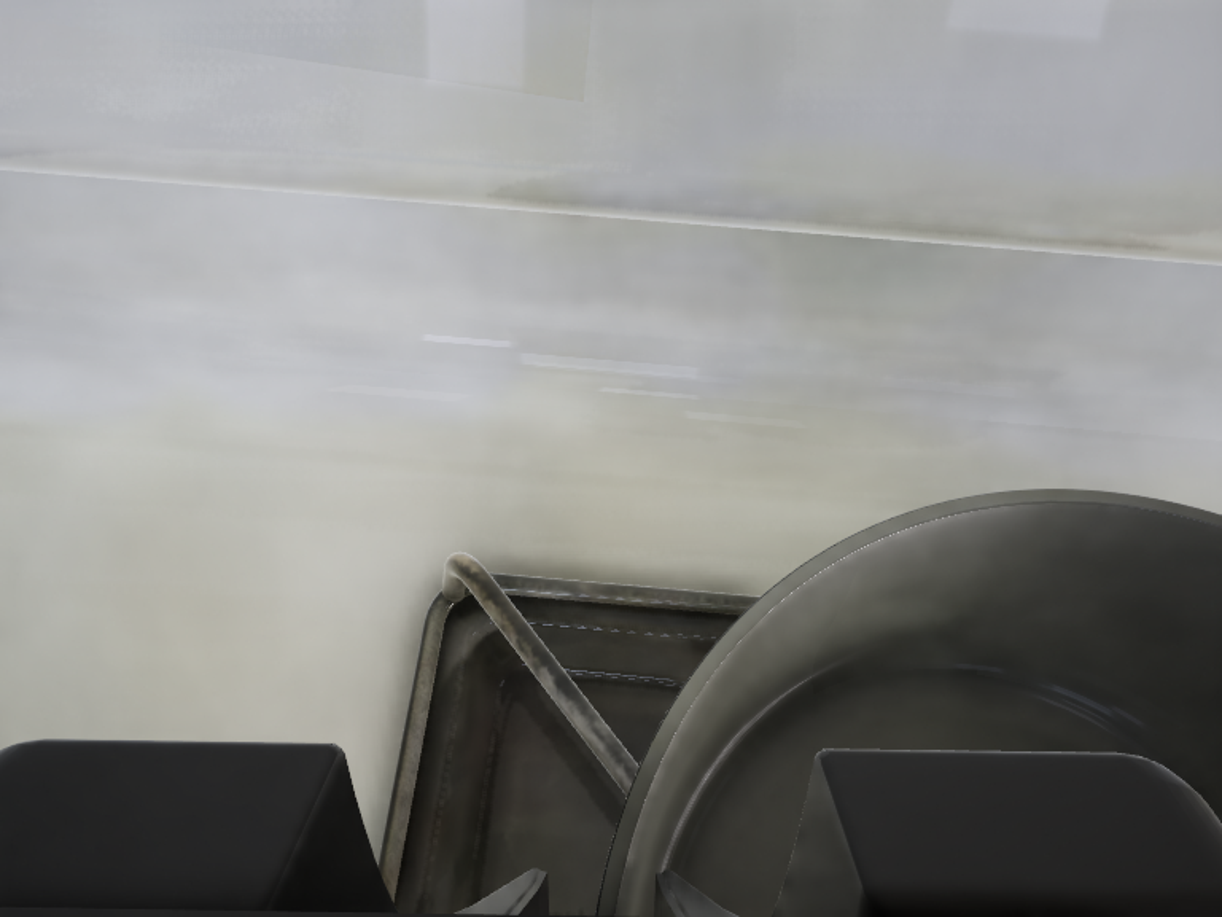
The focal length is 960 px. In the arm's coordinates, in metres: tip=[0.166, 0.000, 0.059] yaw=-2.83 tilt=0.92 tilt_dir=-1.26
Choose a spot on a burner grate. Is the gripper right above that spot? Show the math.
Burner grate: pixel (562, 690)
Where the gripper would land: (604, 911)
Offset right in the picture ≈ -0.011 m
Offset up in the picture ≈ 0.049 m
Picture right, in the arm's axes = (cos(yaw), sin(yaw)) = (cos(-2.83), sin(-2.83)) = (-0.952, -0.307)
Picture up, in the arm's axes = (-sin(yaw), cos(yaw)) = (0.307, -0.952)
Move = offset right × picture right + offset up × picture up = -0.011 × (-0.952, -0.307) + 0.049 × (0.307, -0.952) = (0.026, -0.043) m
New position = tip + move = (0.166, 0.000) + (0.026, -0.043) = (0.192, -0.043) m
Length of the move = √(0.026² + (-0.043)²) = 0.050 m
Lined up (within 0.02 m)? 0.050 ≥ 0.02, so no
